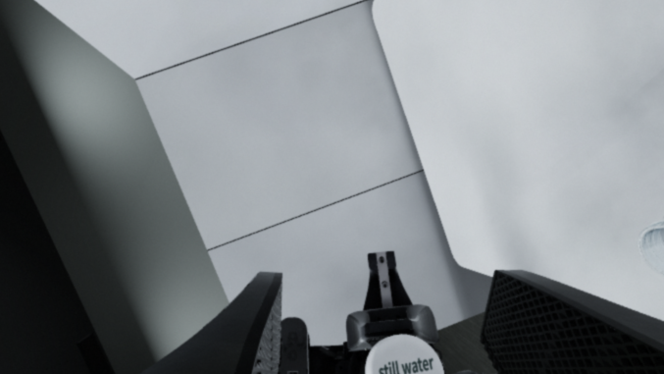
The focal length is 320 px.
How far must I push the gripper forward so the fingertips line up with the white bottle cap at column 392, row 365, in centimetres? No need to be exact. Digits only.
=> 4
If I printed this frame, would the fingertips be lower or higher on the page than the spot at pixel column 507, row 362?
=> higher
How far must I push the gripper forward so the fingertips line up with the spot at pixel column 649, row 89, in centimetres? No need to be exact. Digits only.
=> 22
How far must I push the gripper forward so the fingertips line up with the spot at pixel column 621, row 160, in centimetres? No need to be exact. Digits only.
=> 25
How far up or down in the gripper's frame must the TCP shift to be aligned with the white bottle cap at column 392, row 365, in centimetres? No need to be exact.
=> 5 down
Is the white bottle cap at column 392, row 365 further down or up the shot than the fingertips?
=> down
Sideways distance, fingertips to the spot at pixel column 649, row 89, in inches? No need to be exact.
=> 11 right
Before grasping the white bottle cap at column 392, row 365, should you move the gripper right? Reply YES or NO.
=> YES
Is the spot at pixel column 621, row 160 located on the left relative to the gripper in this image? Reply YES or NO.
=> NO
